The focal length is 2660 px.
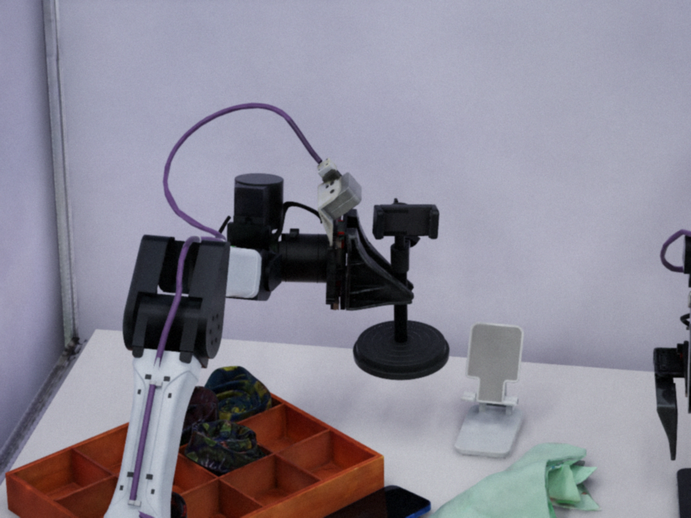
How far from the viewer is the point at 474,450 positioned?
3.133m

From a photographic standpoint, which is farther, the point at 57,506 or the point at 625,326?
the point at 625,326

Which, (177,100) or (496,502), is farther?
(177,100)

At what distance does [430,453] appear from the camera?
314.4 centimetres

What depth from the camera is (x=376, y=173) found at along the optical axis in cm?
331.0

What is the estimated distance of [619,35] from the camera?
316.9 cm

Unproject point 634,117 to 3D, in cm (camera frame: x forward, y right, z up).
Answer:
(321.1, 35.0, 17.1)

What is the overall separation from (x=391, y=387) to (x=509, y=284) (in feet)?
0.663

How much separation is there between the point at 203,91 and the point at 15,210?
280mm

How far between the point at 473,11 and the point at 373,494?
599 millimetres

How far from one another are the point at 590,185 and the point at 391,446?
41.1cm

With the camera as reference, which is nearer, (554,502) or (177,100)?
(554,502)

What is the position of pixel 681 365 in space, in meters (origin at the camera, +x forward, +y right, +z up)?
(3.031, 0.383, -0.122)

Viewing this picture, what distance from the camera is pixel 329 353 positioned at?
337.7 cm

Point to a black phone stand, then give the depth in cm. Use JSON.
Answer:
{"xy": [380, 350], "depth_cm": 311.5}

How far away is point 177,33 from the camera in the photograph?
3280 millimetres

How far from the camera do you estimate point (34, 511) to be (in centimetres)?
299.3

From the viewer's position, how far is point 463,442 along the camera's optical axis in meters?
3.148
